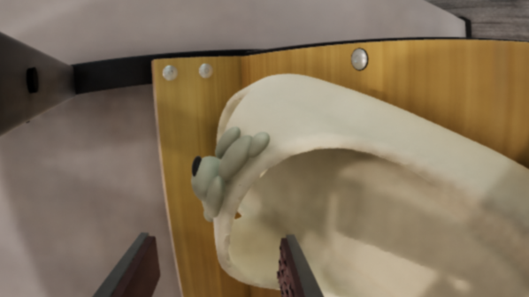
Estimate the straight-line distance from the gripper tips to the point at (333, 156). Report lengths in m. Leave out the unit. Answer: 0.068
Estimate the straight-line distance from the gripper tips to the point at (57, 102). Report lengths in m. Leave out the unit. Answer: 0.107
